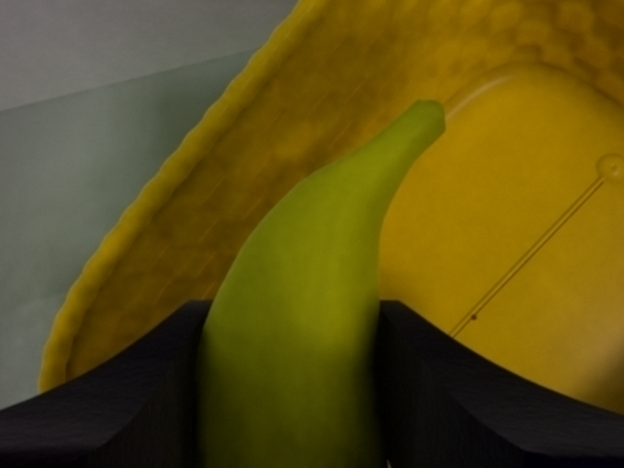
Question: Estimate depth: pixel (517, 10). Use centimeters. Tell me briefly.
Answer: The distance from the camera to pixel (517, 10) is 17.8cm.

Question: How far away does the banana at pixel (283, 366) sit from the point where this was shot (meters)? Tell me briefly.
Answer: From the lens, the banana at pixel (283, 366) is about 0.084m away.

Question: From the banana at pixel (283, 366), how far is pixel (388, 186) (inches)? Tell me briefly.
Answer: The Euclidean distance from the banana at pixel (283, 366) to pixel (388, 186) measures 1.7in.

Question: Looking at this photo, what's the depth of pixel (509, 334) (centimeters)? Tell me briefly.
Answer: The range from the camera to pixel (509, 334) is 20.3cm.

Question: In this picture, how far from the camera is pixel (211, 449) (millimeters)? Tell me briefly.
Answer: Looking through the camera, pixel (211, 449) is about 83mm away.

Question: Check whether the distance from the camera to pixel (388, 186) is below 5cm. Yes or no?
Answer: no

